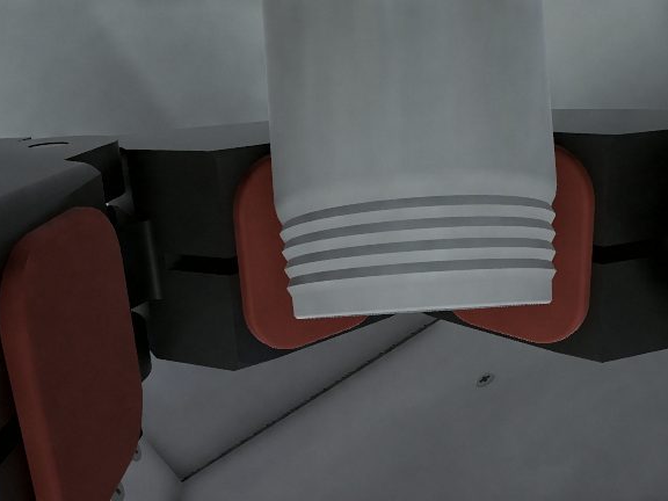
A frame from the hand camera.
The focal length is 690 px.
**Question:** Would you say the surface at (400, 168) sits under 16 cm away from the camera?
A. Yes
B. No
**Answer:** A

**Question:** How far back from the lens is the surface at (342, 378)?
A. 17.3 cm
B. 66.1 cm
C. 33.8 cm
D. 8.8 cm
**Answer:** C

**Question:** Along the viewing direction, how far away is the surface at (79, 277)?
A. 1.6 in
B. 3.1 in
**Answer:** B

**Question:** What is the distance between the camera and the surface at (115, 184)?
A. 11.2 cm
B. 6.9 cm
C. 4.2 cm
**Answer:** A

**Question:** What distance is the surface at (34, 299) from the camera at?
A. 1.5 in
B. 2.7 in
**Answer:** B

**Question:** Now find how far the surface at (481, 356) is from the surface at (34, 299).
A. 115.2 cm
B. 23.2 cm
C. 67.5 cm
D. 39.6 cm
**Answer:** B

